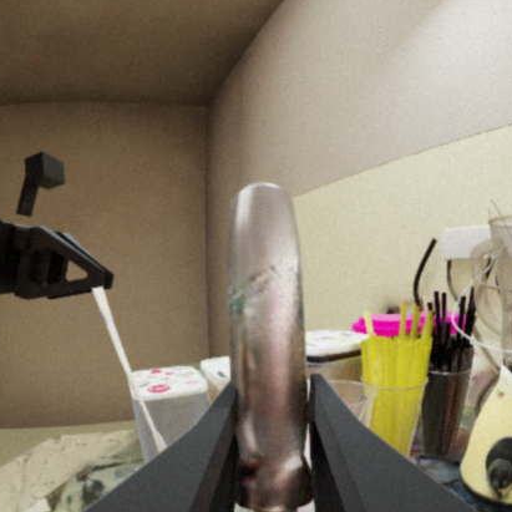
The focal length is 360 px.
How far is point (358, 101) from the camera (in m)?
1.144
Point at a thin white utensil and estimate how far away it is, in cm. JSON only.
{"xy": [104, 304], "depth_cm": 29.8}
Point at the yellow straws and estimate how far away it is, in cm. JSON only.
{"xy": [384, 366], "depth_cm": 44.5}
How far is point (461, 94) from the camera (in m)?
0.755
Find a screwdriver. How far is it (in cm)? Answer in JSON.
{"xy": [259, 272], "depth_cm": 10.6}
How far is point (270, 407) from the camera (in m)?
0.095
